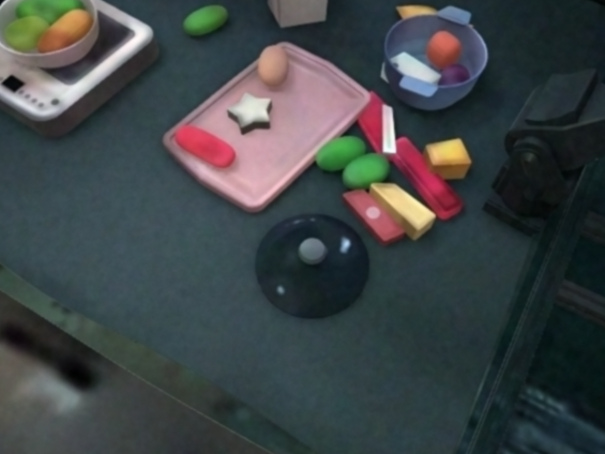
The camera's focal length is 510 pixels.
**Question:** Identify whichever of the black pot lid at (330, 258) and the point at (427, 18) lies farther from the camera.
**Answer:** The point at (427, 18) is the farther one.

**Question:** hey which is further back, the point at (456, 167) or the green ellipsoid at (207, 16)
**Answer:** The farther one is the green ellipsoid at (207, 16).

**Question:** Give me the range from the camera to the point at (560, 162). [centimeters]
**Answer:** Its depth is about 45.2 cm.

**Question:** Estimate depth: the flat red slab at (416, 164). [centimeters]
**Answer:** The flat red slab at (416, 164) sits about 59.0 cm away.

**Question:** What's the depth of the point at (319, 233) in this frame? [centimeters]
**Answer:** The point at (319, 233) sits about 54.1 cm away.

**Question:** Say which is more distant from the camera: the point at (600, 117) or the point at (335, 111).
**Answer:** That's the point at (335, 111).

